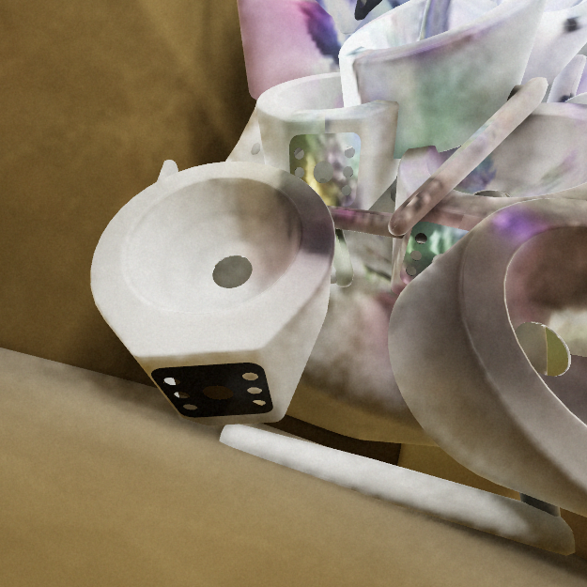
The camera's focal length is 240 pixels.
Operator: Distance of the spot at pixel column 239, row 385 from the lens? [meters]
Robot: 0.105 metres
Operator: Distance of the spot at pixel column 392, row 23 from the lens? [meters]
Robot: 0.187 metres
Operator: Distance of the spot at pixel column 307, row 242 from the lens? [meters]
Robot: 0.113 metres
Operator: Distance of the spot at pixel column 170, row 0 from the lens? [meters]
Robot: 0.235 metres
